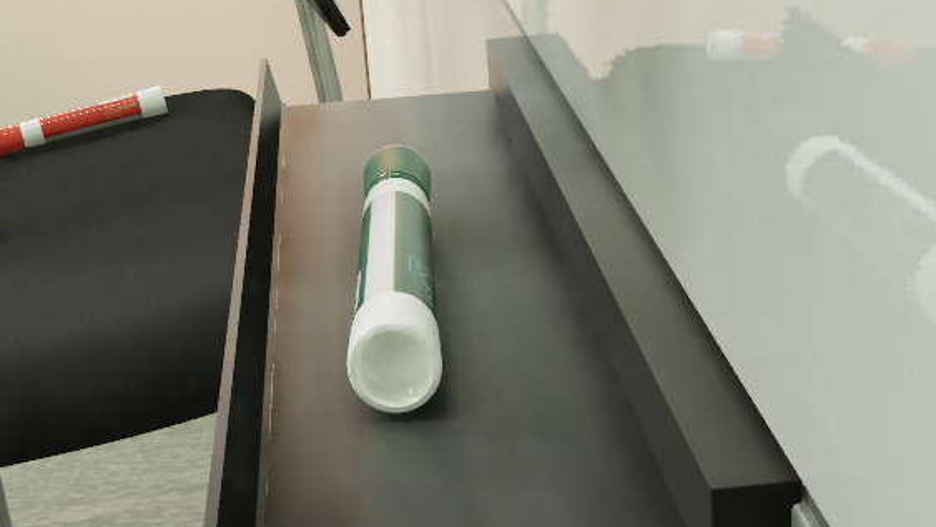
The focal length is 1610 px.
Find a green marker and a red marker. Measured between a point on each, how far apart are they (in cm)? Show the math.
Green marker: at (403, 270), depth ≈ 30.7 cm
Red marker: at (88, 122), depth ≈ 101.6 cm
Offset in the image plane ≈ 25.7 cm
Depth offset = 101.6 - 30.7 = 70.9 cm
Straight-line distance = √(offset in the image plane² + depth offset²) = √(25.7² + 70.9²) = 75.4 cm
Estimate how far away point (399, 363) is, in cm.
28.9
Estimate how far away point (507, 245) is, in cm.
37.1
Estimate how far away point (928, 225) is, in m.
0.16
